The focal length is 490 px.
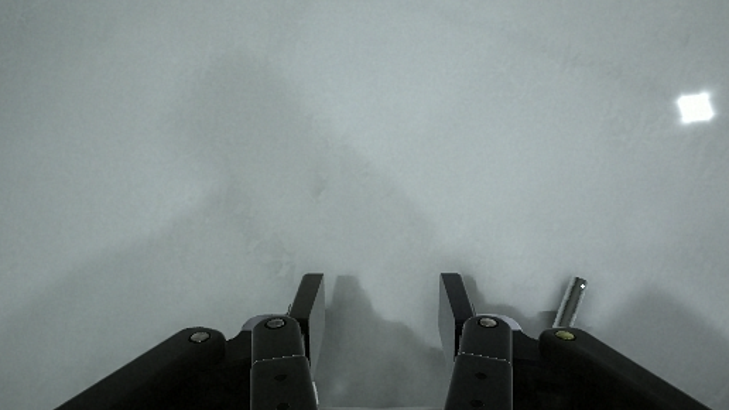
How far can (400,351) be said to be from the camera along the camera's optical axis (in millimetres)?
187

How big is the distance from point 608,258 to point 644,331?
0.102ft

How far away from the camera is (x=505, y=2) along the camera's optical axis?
9.69 inches

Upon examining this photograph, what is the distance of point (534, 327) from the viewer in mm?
188

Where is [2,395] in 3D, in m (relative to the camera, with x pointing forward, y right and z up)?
(0.188, -0.134, -0.071)

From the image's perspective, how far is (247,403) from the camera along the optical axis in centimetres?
12.1

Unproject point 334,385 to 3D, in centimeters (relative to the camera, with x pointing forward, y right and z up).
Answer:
(18.4, -1.1, -6.8)

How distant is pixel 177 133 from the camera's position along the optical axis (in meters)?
0.23

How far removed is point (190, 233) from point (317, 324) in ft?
0.28

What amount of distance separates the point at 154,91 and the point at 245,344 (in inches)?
6.13

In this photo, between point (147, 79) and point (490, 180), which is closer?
point (490, 180)

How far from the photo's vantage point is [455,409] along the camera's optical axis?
0.08 metres

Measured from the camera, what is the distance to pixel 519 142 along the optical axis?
8.56 inches

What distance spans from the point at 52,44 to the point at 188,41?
2.60 inches

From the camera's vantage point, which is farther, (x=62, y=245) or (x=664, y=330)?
(x=62, y=245)

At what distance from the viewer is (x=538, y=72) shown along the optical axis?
0.23 metres
